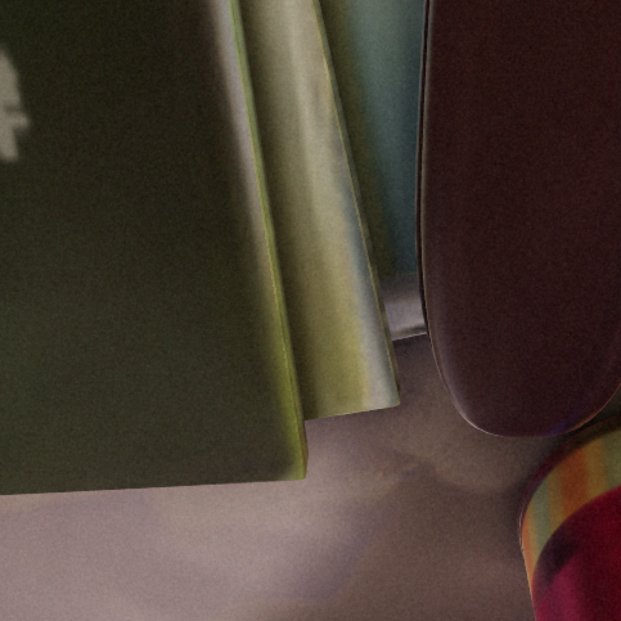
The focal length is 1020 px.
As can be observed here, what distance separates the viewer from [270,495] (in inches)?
11.90

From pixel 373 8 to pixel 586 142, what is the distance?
5.4 centimetres

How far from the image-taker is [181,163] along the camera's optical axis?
0.687ft

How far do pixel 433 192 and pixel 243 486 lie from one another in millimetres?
131

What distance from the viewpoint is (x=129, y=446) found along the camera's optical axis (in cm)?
24.7

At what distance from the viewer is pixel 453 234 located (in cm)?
20.6

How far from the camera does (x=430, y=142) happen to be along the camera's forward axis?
20.0 centimetres

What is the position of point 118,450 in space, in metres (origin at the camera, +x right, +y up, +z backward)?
(-0.046, -0.034, -0.248)

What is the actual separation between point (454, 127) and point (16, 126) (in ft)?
0.286

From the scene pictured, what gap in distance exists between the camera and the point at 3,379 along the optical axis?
23.9 centimetres

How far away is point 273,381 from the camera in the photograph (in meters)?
0.235

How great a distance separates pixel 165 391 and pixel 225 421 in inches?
0.62

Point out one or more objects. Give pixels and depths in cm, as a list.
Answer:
- brown glasses case [607,30]: 18.2 cm

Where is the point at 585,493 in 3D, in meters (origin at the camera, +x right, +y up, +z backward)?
(0.073, -0.049, -0.266)

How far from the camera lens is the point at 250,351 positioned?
0.232 meters

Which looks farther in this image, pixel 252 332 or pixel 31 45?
pixel 252 332
